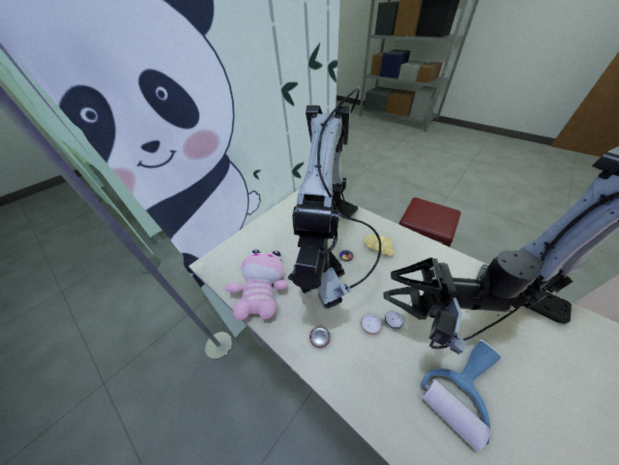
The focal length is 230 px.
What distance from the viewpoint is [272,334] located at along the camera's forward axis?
57.8 centimetres

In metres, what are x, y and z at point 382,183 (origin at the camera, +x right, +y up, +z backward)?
(0.721, 0.482, -2.298)

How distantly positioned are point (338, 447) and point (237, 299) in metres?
0.84

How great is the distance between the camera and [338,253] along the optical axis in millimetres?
751

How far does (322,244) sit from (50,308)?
200.9 cm

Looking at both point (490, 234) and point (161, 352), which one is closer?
point (161, 352)

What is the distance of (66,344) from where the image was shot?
131.2 cm

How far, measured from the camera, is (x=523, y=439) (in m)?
0.43

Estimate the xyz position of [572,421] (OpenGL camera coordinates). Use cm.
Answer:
(49.9, -35.9, -44.3)

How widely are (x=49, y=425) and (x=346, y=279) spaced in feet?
5.03

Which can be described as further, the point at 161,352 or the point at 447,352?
the point at 161,352

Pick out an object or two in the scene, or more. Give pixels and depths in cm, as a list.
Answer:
- lint roller (442, 403): 43.5 cm
- pink plush toy (261, 299): 58.8 cm

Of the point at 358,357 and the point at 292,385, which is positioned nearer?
the point at 358,357

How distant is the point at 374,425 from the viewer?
1.474ft

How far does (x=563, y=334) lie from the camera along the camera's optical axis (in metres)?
0.55

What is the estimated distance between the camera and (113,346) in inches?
50.98

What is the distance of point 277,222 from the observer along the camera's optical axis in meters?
0.86

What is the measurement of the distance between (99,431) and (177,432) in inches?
14.03
